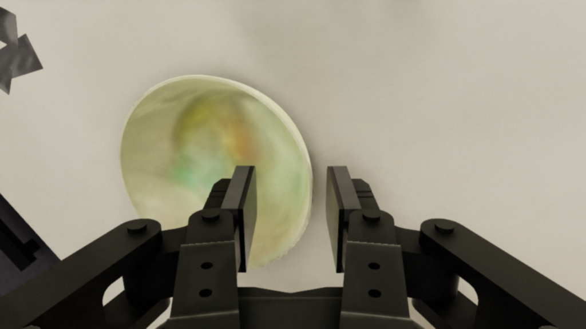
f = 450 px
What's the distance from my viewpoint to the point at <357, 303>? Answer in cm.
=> Approx. 8.2 cm.
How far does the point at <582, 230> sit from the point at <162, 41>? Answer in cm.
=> Approx. 19.3 cm.
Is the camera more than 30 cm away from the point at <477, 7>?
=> No.
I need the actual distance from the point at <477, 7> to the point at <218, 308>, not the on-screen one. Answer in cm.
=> Approx. 14.0 cm.
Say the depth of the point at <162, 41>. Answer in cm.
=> Approx. 20.0 cm.
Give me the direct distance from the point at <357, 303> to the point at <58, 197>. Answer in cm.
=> Approx. 22.3 cm.
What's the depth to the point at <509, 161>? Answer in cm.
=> Approx. 17.7 cm.
